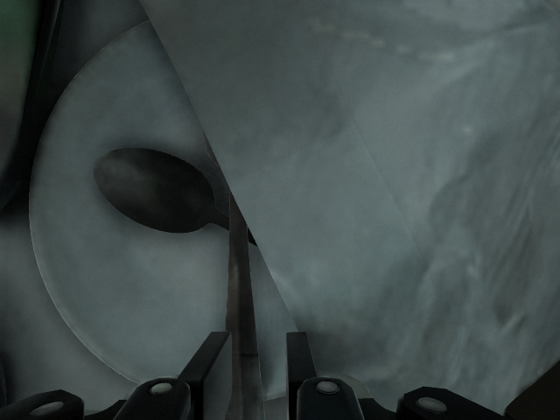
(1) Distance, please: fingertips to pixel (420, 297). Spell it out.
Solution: Sixty-two millimetres.
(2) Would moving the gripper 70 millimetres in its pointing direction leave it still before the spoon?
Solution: No.
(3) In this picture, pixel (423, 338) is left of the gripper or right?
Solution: Right.
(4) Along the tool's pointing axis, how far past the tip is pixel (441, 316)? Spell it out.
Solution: Nine millimetres.
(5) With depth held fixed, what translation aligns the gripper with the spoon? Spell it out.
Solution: Left by forty-seven millimetres, then up by fifty-eight millimetres.
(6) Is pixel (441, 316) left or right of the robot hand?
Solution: Right.
